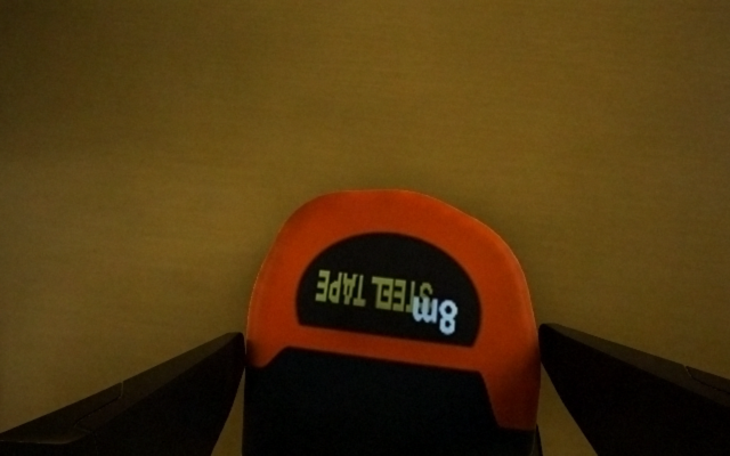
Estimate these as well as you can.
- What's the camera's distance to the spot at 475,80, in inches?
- 6.8 in
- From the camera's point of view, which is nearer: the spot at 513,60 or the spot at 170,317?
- The spot at 170,317
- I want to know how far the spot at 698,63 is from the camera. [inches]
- 6.8 in
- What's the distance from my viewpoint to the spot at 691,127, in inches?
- 6.4 in
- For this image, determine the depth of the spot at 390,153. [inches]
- 6.3 in
